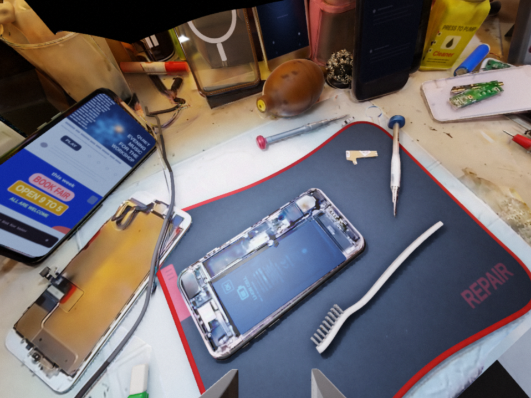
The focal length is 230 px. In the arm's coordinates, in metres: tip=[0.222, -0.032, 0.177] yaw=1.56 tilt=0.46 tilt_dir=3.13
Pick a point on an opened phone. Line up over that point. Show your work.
Opened phone: at (240, 277)
Where the gripper would land: (278, 351)
Offset right in the image ≈ -0.034 m
Offset up in the image ≈ 0.054 m
Image right, in the arm's axes = (cos(yaw), sin(yaw)) = (cos(1.56), sin(1.56)) = (0.011, 1.000)
Image up, in the arm's axes = (-sin(yaw), cos(yaw)) = (-1.000, 0.011)
Move = offset right × image right + offset up × image up = -0.034 × (0.011, 1.000) + 0.054 × (-1.000, 0.011) = (-0.054, -0.033) m
Goal = tip + move = (0.222, -0.032) + (-0.054, -0.033) = (0.168, -0.065) m
Distance to move = √((-0.054)² + (-0.033)²) = 0.063 m
Lined up before the move (within 0.02 m)? 0.063 ≥ 0.02, so no
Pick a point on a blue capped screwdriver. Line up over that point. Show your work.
Blue capped screwdriver: at (395, 188)
Where the gripper would land: (278, 351)
Offset right in the image ≈ 0.114 m
Offset up in the image ≈ 0.140 m
Image right, in the arm's axes = (cos(yaw), sin(yaw)) = (cos(1.56), sin(1.56)) = (0.011, 1.000)
Image up, in the arm's axes = (-sin(yaw), cos(yaw)) = (-1.000, 0.011)
Move = offset right × image right + offset up × image up = 0.114 × (0.011, 1.000) + 0.140 × (-1.000, 0.011) = (-0.139, 0.116) m
Goal = tip + move = (0.222, -0.032) + (-0.139, 0.116) = (0.083, 0.084) m
Distance to move = √((-0.139)² + 0.116²) = 0.181 m
Lined up before the move (within 0.02 m)? 0.181 ≥ 0.02, so no
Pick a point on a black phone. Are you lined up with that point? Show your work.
Black phone: at (388, 36)
Where the gripper would land: (278, 351)
Offset right in the image ≈ 0.118 m
Offset up in the image ≈ 0.305 m
Image right, in the arm's axes = (cos(yaw), sin(yaw)) = (cos(1.56), sin(1.56)) = (0.011, 1.000)
Image up, in the arm's axes = (-sin(yaw), cos(yaw)) = (-1.000, 0.011)
Move = offset right × image right + offset up × image up = 0.118 × (0.011, 1.000) + 0.305 × (-1.000, 0.011) = (-0.304, 0.121) m
Goal = tip + move = (0.222, -0.032) + (-0.304, 0.121) = (-0.082, 0.089) m
Distance to move = √((-0.304)² + 0.121²) = 0.327 m
Lined up (within 0.02 m)? 0.327 ≥ 0.02, so no
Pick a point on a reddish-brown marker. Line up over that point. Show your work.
Reddish-brown marker: at (125, 67)
Where the gripper would land: (278, 351)
Offset right in the image ≈ -0.211 m
Offset up in the image ≈ 0.325 m
Image right, in the arm's axes = (cos(yaw), sin(yaw)) = (cos(1.56), sin(1.56)) = (0.011, 1.000)
Image up, in the arm's axes = (-sin(yaw), cos(yaw)) = (-1.000, 0.011)
Move = offset right × image right + offset up × image up = -0.211 × (0.011, 1.000) + 0.325 × (-1.000, 0.011) = (-0.327, -0.207) m
Goal = tip + move = (0.222, -0.032) + (-0.327, -0.207) = (-0.105, -0.239) m
Distance to move = √((-0.327)² + (-0.207)²) = 0.387 m
Lined up before the move (within 0.02 m)? 0.387 ≥ 0.02, so no
